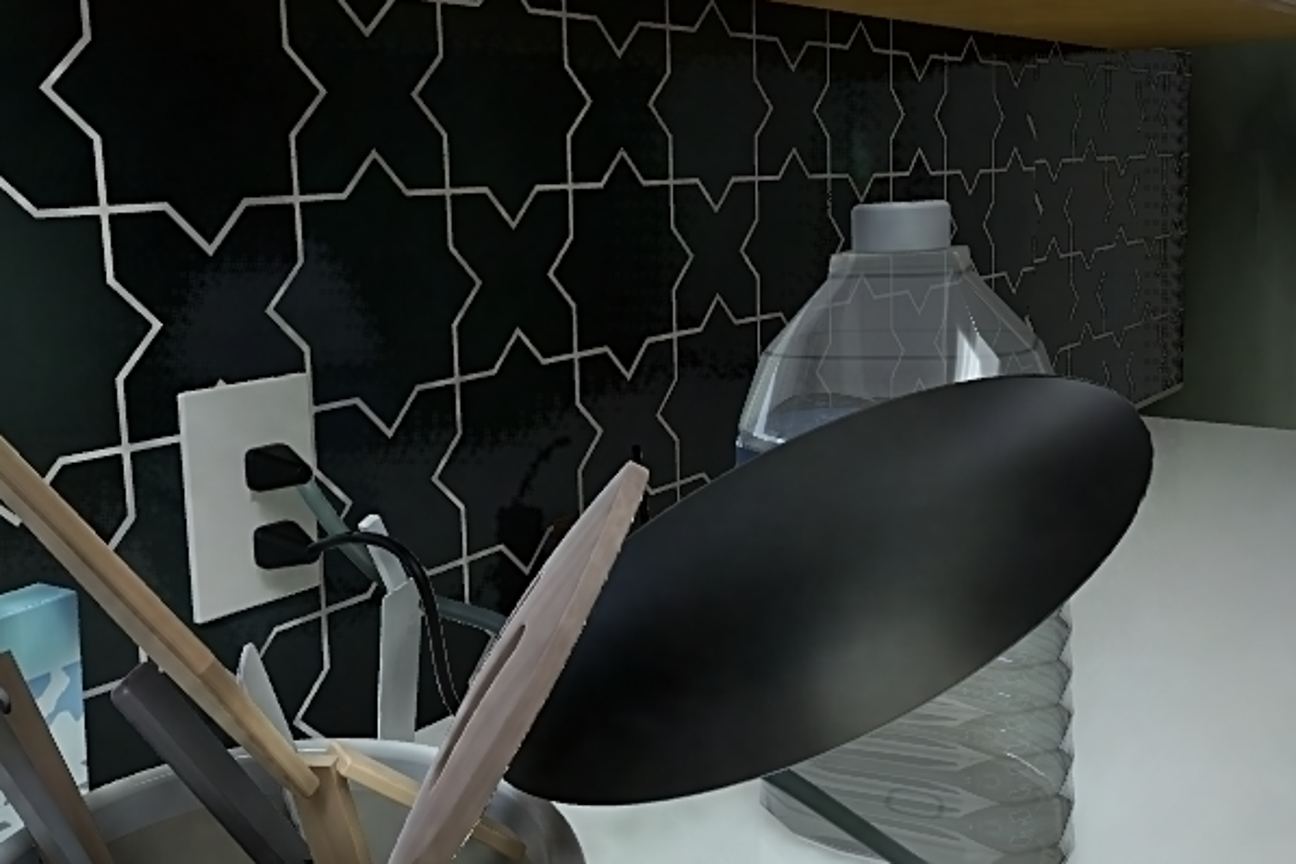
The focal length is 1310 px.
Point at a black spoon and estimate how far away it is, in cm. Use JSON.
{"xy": [977, 532], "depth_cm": 24.3}
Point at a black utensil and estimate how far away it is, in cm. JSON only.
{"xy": [176, 741], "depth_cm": 29.5}
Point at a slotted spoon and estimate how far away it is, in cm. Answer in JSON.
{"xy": [498, 739], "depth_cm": 19.6}
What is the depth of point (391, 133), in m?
0.723
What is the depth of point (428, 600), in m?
0.562
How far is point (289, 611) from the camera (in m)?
0.691
